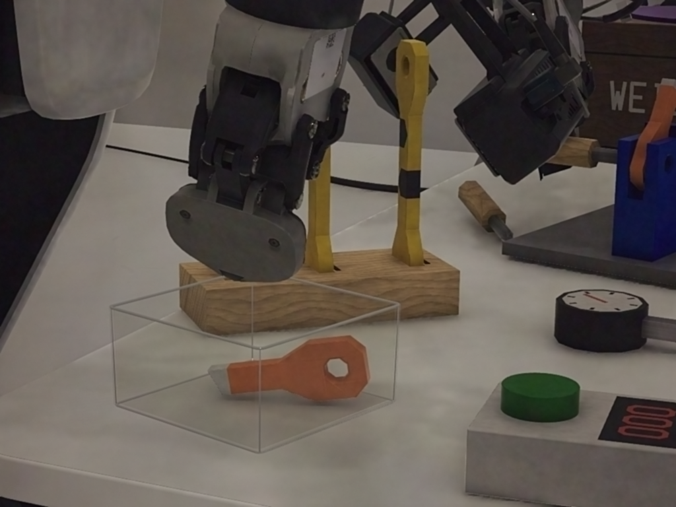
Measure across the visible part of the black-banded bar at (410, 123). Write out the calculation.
Physical size: about 11.8 cm
Endpoints: (407, 265), (413, 39)
Size in pixels = sqrt((413 - 407)^2 + (265 - 39)^2) = 226 px
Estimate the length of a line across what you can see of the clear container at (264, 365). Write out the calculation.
Physical size: about 12.2 cm
Endpoints: (111, 361), (397, 369)
Size in pixels = sqrt((397 - 111)^2 + (369 - 361)^2) = 286 px
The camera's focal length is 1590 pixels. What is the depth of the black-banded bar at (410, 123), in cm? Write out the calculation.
Distance = focal length * physical size / size in pixels = 1590 * 11.8 / 226 = 83.0 cm
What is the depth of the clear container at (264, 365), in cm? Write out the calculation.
Distance = focal length * physical size / size in pixels = 1590 * 12.2 / 286 = 67.8 cm
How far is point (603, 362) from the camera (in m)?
0.760
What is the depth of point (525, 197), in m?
1.135
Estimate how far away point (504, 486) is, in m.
0.591
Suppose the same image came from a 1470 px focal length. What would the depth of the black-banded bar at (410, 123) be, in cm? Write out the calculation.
Distance = focal length * physical size / size in pixels = 1470 * 11.8 / 226 = 76.8 cm
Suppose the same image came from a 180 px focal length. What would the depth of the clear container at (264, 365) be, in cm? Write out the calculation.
Distance = focal length * physical size / size in pixels = 180 * 12.2 / 286 = 7.7 cm
